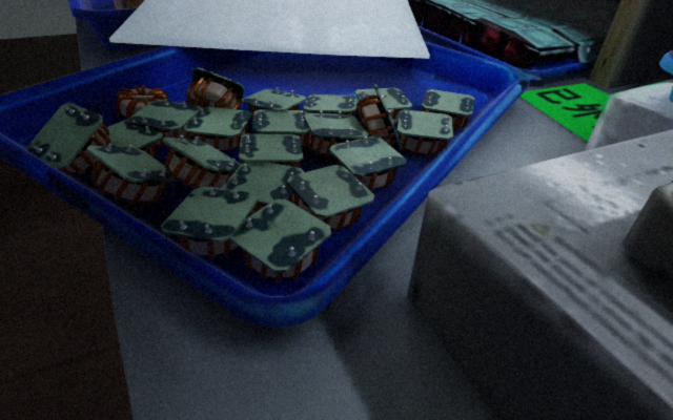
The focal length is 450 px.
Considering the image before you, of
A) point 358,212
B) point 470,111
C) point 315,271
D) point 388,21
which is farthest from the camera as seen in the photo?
point 388,21

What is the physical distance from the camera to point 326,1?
0.464 metres

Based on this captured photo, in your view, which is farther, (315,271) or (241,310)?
(315,271)

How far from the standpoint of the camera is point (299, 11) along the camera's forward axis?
1.435ft

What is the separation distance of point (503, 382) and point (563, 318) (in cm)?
4.2

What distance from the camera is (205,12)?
413 mm

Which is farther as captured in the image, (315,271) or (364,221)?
(364,221)

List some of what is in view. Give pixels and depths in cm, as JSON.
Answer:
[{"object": "toroid coil", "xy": [205, 230], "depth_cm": 19.9}]

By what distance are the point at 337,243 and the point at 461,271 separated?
0.262 feet

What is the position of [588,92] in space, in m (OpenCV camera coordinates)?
(0.229, -0.106, 0.405)

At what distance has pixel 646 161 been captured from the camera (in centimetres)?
19.9

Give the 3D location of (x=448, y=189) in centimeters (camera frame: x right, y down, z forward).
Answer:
(4.2, -0.8, 16.8)

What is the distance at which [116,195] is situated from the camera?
0.223 m

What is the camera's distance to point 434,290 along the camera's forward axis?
0.586 feet

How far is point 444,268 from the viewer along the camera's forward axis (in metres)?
0.169

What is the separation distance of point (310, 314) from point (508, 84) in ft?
0.955

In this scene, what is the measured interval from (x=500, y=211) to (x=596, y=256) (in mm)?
33

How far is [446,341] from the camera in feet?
0.589
